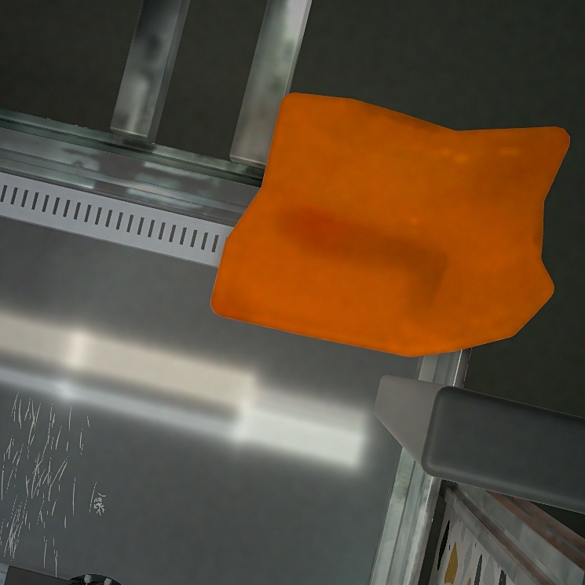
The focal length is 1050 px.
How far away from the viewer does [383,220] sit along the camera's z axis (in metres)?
1.033

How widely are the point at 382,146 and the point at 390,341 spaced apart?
0.632ft

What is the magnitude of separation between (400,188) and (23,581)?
0.530m

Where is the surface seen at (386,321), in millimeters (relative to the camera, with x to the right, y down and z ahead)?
(92, 28, 1025)

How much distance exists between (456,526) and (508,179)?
338 mm

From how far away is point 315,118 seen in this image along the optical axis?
3.415ft

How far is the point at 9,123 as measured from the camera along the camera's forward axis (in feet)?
3.518

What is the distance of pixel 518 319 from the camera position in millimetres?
1004

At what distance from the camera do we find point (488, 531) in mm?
825

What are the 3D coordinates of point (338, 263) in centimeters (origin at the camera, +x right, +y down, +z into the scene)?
(4.5, -2.8, 103.1)

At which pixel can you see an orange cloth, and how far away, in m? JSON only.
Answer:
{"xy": [472, 272], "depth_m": 1.022}

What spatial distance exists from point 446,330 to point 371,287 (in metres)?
0.084

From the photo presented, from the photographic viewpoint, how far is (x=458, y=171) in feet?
3.386

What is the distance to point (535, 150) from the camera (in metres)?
1.023

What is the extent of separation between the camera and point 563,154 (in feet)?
3.335
